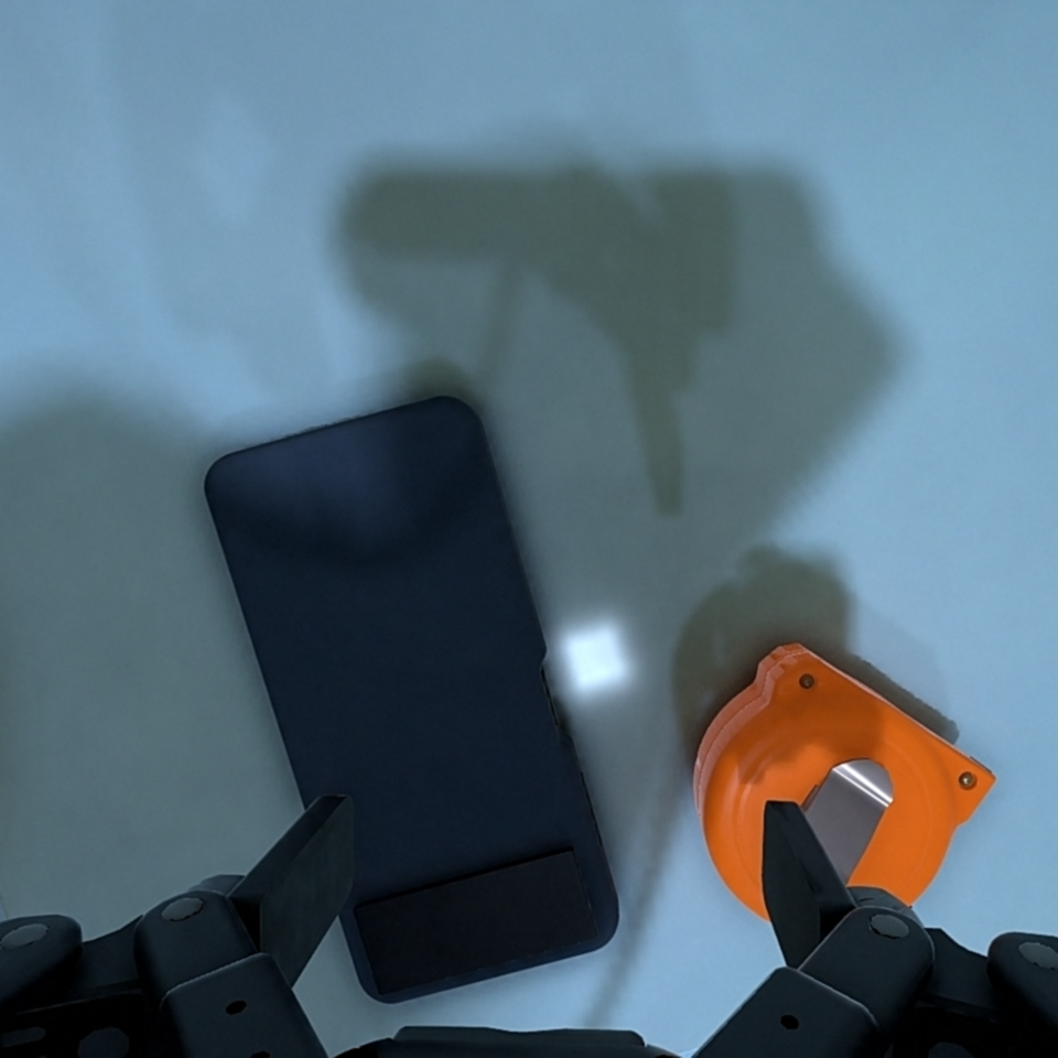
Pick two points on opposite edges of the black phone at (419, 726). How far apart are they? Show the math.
Actual span ≈ 16.5 cm
Edges: (333, 424), (492, 978)
Span in pixels = sqrt((492 - 333)^2 + (978 - 424)^2) = 576 px
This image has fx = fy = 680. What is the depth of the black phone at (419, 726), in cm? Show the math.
Distance from the camera = focal length * actual span / span in pixels = 680 * 16.5 / 576 = 19.5 cm
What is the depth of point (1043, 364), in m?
0.201
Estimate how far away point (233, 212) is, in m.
0.198
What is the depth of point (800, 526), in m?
0.204
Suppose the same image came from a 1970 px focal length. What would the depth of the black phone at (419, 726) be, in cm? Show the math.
Distance from the camera = focal length * actual span / span in pixels = 1970 * 16.5 / 576 = 56.4 cm
